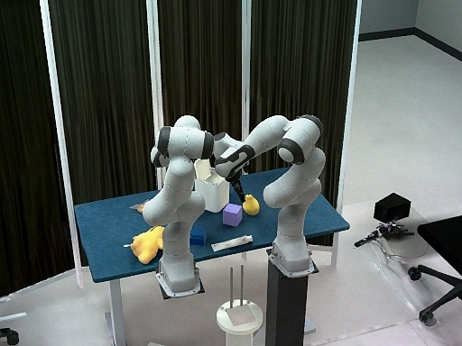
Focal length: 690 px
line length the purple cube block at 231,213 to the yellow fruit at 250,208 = 0.12 m
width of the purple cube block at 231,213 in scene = 0.09 m
